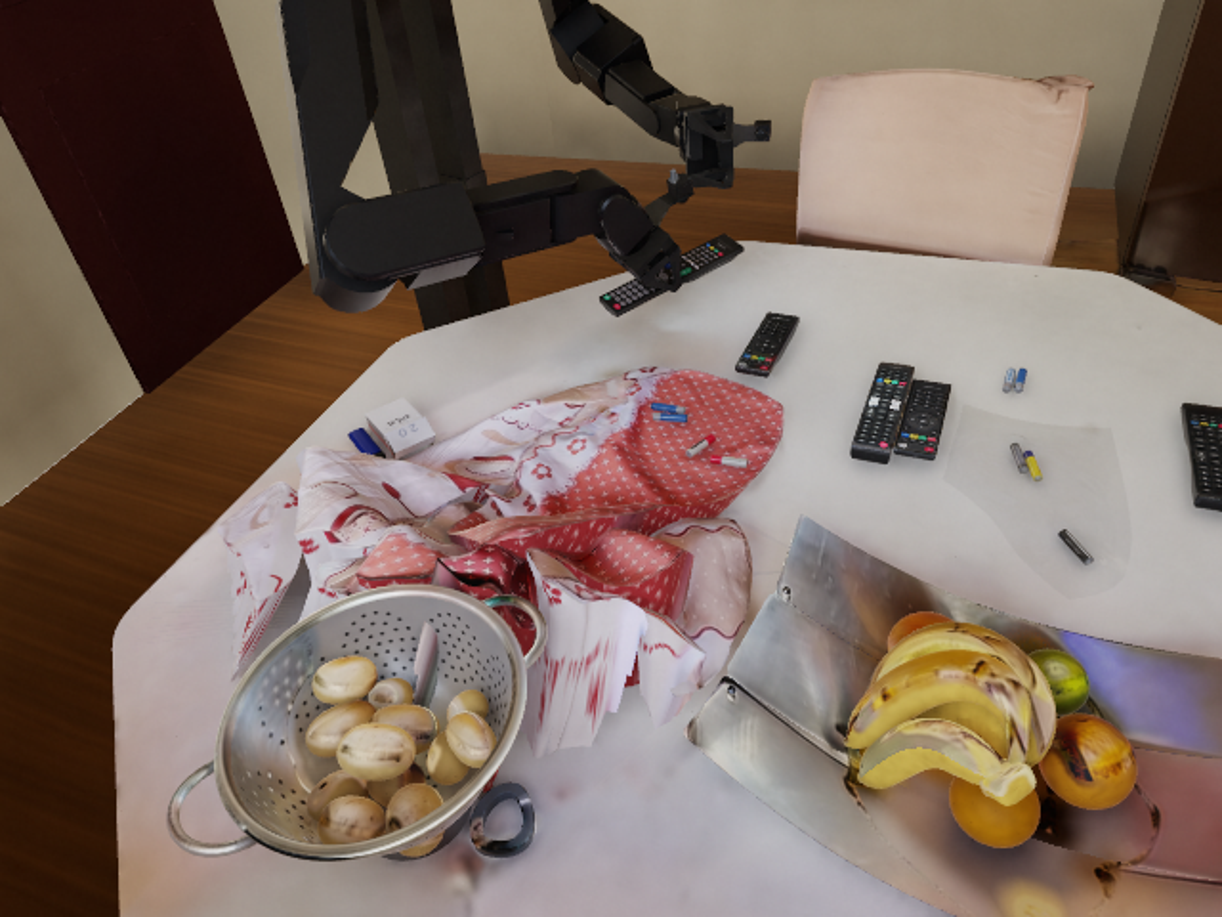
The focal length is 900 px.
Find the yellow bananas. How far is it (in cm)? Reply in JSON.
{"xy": [927, 679], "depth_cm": 67.5}
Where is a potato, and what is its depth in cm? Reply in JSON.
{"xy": [359, 753], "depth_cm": 67.7}
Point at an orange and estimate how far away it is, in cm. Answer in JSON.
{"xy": [1087, 770], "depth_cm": 65.6}
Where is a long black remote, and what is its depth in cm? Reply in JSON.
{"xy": [716, 253], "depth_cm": 126.8}
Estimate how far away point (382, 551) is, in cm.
80.0
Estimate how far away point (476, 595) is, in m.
0.75
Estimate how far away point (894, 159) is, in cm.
136.0
